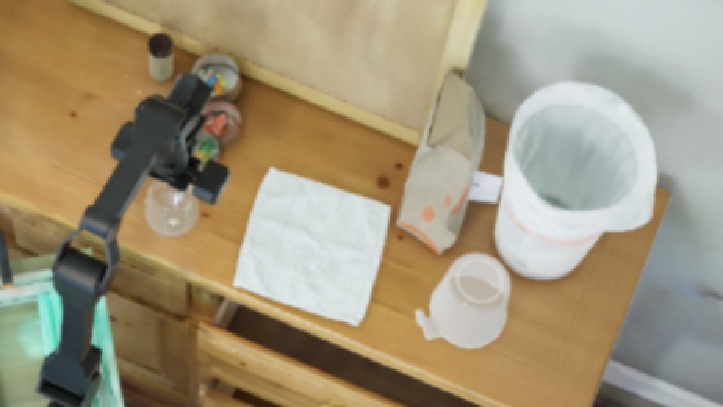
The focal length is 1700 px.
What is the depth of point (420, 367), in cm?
276.3
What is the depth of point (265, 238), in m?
2.83
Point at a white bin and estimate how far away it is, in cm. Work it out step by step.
Location: (571, 157)
Edge pixels: (503, 172), (654, 195)
Apparent size = √((654 - 503)² + (195 - 172)²) = 153 px
Physical size ≈ 23.4 cm
Depth = focal length · physical size / apparent size = 1700 · 23.4 / 153 = 260.0 cm
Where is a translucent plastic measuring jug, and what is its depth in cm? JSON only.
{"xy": [474, 296], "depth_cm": 269.2}
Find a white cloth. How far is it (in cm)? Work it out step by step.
Location: (327, 260)
Edge pixels: (247, 225), (378, 267)
Apparent size = √((378 - 247)² + (267 - 225)²) = 138 px
Physical size ≈ 23.1 cm
Depth = focal length · physical size / apparent size = 1700 · 23.1 / 138 = 284.6 cm
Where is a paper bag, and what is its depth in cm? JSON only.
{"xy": [449, 163], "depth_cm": 265.6}
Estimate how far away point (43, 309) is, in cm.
282.0
